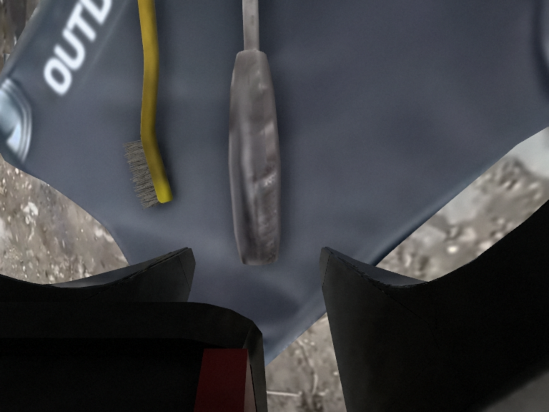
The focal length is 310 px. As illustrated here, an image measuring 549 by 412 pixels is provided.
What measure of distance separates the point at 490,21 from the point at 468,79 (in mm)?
23

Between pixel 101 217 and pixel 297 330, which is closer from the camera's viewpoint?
pixel 297 330

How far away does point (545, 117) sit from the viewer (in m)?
0.12

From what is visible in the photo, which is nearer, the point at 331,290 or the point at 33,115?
the point at 331,290

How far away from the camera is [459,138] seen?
0.448 ft

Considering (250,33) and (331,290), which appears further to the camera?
(250,33)

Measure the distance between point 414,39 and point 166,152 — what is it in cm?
16.5

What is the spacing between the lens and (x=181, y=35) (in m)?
0.20

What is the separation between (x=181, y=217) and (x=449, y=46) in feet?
0.59

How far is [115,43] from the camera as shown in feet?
0.72

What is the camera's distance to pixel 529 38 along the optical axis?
0.12m

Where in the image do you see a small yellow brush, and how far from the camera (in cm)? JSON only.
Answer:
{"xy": [146, 166], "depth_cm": 20.2}

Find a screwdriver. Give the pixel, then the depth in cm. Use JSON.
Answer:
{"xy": [246, 187], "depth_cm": 15.9}

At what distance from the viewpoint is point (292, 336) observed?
0.18m

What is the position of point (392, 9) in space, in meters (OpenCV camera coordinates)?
(0.057, -0.095, 0.149)

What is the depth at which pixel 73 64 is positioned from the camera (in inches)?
8.94

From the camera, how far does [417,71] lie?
147mm

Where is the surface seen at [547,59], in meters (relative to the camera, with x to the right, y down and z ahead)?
(0.105, -0.056, 0.118)

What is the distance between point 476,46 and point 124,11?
0.22 metres
